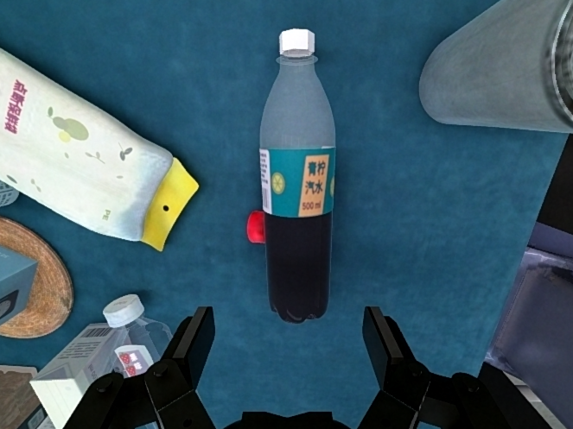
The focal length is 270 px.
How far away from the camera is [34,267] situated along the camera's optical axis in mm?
284

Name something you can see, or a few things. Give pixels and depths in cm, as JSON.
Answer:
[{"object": "soda bottle", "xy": [291, 257], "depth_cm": 21.8}, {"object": "round woven mat", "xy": [42, 305], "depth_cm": 30.5}]

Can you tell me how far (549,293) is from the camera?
407 millimetres

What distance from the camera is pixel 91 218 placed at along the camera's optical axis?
238 mm

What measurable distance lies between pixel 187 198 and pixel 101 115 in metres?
0.091

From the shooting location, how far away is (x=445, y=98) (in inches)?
7.74

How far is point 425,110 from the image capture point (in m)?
0.239

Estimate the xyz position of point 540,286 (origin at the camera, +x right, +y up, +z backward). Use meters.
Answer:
(0.412, -0.117, -0.422)

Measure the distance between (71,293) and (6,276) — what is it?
0.058m

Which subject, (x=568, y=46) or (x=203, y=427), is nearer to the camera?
(x=203, y=427)

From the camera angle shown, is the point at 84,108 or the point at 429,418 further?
the point at 84,108

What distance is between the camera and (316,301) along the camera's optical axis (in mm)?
234

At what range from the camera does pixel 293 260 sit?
8.60 inches

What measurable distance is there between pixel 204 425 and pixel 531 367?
1.891ft

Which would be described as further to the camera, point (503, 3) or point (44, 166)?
point (44, 166)

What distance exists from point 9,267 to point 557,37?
42.8 centimetres

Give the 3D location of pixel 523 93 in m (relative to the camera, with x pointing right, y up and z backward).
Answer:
(0.113, 0.058, -0.128)

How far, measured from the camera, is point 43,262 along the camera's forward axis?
0.288 metres
